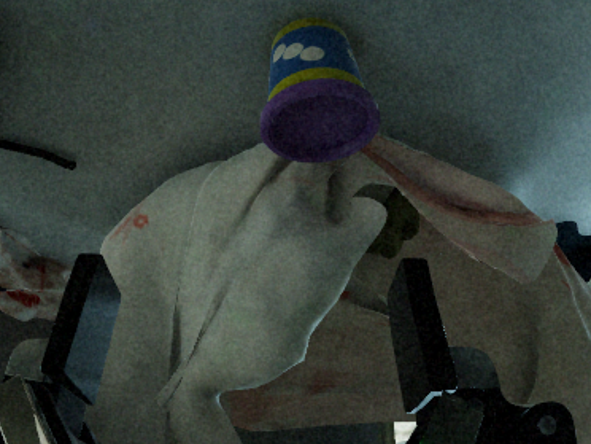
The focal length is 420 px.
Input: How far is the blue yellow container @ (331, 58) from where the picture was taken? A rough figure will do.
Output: 16cm
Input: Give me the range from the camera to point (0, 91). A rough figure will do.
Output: 20cm
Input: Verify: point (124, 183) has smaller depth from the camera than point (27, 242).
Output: Yes
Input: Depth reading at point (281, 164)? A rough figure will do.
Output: 22cm
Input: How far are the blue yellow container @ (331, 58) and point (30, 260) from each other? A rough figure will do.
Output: 44cm
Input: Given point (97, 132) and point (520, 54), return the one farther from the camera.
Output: Point (97, 132)
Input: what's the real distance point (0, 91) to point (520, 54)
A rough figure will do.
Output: 31cm
